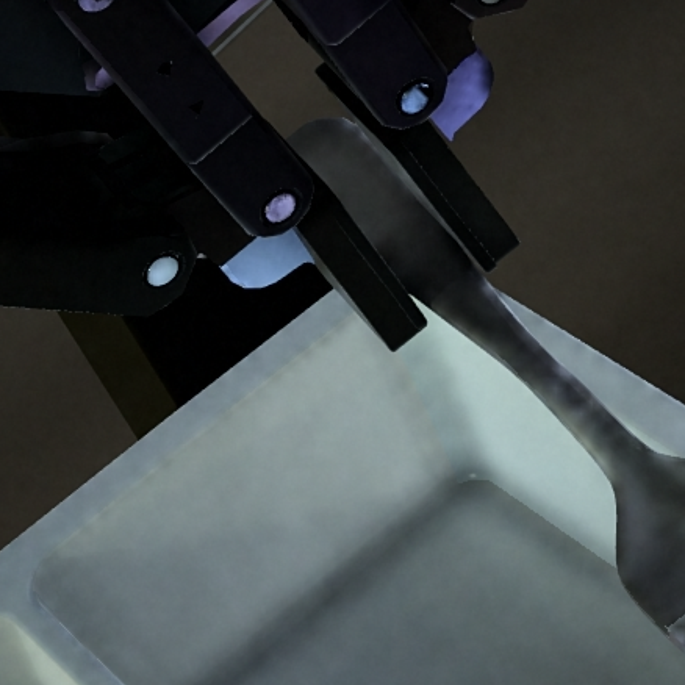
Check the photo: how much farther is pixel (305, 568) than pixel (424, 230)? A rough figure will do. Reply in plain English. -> Something like 11 cm.
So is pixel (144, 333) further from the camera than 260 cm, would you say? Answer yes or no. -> No
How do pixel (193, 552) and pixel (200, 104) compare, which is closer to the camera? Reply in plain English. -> It's pixel (200, 104).
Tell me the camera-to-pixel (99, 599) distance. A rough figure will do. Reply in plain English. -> That's 65 cm.
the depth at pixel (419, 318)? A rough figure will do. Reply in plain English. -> Its depth is about 55 cm.
